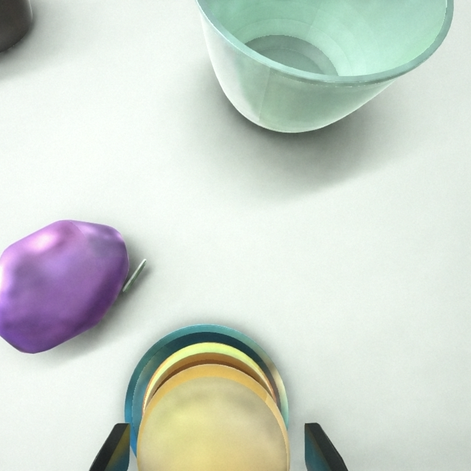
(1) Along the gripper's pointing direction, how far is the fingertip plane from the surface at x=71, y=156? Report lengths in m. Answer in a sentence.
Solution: The approach depth from the fingertips to the surface at x=71, y=156 is about 0.061 m.
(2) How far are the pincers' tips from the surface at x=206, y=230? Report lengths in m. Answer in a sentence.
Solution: The distance separating the surface at x=206, y=230 from the fingertips is 0.122 m.
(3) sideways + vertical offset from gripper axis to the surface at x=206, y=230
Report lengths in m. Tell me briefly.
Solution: You'd move 0.007 m left and 0.110 m up.
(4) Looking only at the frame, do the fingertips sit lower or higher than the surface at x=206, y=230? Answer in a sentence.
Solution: In the frame, the fingertips appear lower than the surface at x=206, y=230.
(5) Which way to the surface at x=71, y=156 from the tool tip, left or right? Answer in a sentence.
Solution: To reach the surface at x=71, y=156, the hand has to go left.
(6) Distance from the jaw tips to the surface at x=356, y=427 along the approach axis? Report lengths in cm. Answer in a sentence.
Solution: The approach depth from the fingertips to the surface at x=356, y=427 is about 2.9 cm.
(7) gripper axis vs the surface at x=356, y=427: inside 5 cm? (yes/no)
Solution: No.
